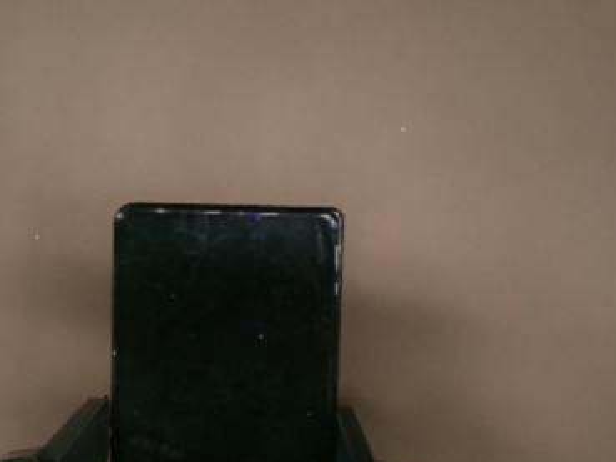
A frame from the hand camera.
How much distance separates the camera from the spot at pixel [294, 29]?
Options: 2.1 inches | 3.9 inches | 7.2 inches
7.2 inches
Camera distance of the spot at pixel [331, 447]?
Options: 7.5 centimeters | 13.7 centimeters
13.7 centimeters
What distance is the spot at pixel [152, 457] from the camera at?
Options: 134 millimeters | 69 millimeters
134 millimeters
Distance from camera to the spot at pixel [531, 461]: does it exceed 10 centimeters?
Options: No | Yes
Yes
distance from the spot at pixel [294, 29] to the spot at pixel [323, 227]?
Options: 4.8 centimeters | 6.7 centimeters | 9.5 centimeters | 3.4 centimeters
9.5 centimeters
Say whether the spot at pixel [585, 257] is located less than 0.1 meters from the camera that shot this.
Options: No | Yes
No
